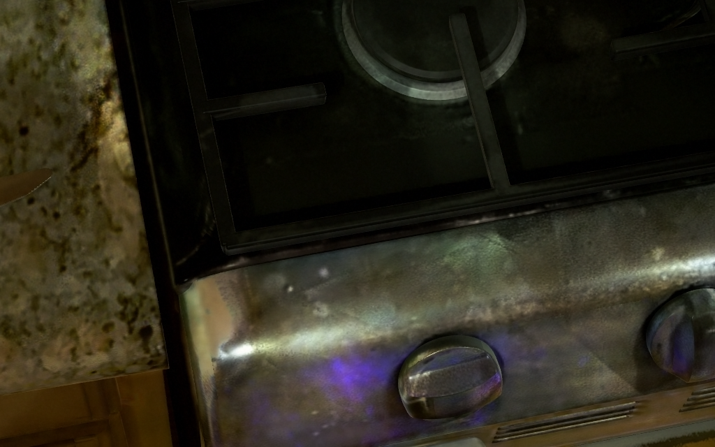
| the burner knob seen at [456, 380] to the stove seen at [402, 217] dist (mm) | 83 |
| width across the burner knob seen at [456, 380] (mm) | 50 |
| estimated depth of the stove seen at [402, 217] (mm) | 954 |
